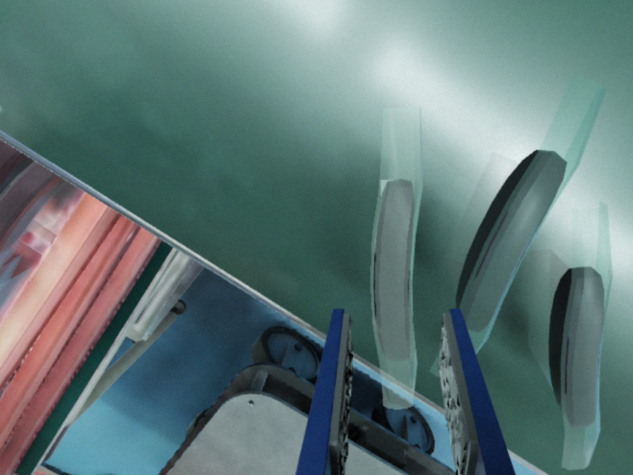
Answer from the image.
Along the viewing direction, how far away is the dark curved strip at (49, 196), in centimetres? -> 33.5 centimetres
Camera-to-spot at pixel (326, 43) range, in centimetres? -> 22.0 centimetres
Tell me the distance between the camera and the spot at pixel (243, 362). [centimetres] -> 122.1 centimetres
